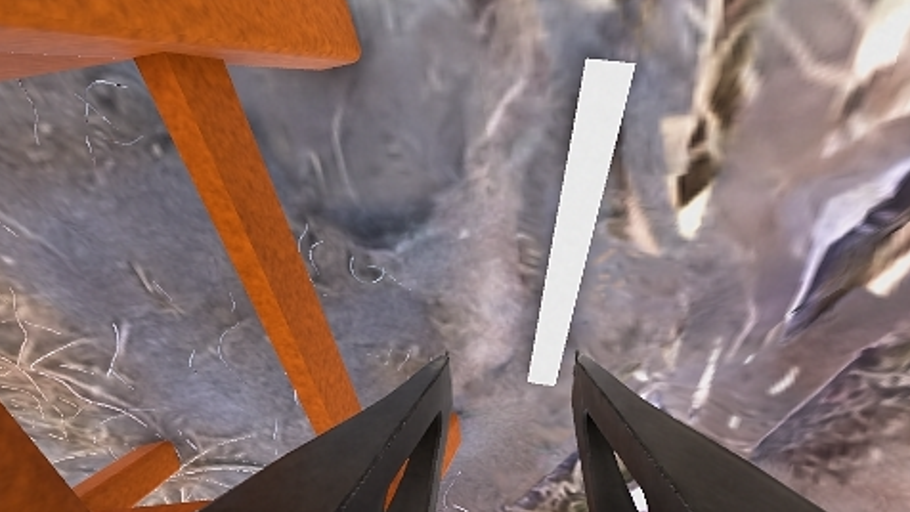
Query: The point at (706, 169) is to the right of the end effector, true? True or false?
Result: true
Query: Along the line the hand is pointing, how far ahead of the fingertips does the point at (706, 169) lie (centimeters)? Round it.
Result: about 10 cm
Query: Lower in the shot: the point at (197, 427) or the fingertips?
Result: the point at (197, 427)
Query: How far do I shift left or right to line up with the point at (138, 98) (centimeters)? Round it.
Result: 21 cm left
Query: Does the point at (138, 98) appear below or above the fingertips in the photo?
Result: above
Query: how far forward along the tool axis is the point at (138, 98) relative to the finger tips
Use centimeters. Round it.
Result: about 14 cm
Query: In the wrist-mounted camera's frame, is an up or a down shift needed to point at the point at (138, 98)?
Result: up
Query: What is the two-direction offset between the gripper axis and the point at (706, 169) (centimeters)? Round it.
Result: 10 cm right, then 5 cm up
